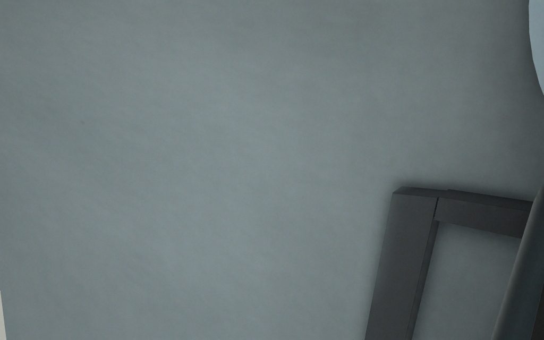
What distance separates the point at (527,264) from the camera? Approx. 3.9 in.
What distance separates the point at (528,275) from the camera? Approx. 3.9 in.
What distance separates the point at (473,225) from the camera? Approx. 7.2 in.
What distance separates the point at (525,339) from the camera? Approx. 4.0 in.
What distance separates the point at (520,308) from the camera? Approx. 4.0 in.
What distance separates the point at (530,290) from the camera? Approx. 3.9 in.
